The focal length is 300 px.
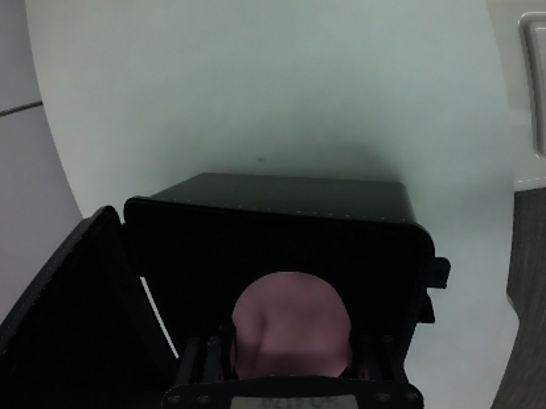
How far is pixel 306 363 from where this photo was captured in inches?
4.69

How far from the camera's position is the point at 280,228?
0.898ft

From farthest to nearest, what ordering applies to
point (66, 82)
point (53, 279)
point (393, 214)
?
point (66, 82) → point (393, 214) → point (53, 279)

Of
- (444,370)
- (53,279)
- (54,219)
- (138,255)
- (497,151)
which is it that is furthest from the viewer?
(54,219)

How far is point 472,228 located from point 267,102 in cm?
21.0

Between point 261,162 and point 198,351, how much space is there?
0.590ft

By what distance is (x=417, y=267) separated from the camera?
0.146m

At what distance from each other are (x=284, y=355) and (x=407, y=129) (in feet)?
0.595

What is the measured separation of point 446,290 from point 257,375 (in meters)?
0.220

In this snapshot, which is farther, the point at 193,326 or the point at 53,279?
the point at 193,326

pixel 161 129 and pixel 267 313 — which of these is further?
pixel 161 129

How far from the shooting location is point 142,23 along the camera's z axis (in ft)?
0.817

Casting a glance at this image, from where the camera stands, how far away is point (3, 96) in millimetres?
303

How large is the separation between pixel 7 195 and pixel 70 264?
33.8cm

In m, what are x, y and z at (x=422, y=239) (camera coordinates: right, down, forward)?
(0.074, 0.018, 0.135)

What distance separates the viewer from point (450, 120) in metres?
0.192

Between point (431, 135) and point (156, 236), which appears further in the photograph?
point (156, 236)

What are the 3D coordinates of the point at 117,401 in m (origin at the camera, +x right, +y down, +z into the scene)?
(-0.124, 0.158, 0.178)

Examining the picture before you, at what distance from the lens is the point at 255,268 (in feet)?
1.007

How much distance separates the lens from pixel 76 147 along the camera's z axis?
36.8 centimetres

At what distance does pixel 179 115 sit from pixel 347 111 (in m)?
0.164

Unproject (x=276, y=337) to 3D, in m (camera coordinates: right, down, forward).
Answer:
(0.001, 0.059, 0.123)

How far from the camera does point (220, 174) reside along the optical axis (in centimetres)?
27.2
